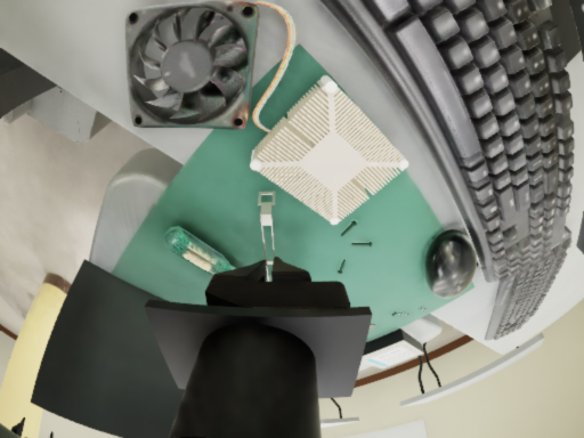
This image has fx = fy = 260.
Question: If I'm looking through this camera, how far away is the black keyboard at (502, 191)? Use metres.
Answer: 0.171

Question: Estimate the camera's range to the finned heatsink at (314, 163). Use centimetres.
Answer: 15.5

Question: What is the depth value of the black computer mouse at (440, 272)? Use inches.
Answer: 9.7

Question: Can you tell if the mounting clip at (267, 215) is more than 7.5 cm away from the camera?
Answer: yes

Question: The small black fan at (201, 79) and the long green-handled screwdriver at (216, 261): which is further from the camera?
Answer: long green-handled screwdriver

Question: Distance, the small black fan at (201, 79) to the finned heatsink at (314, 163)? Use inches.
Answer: 3.2

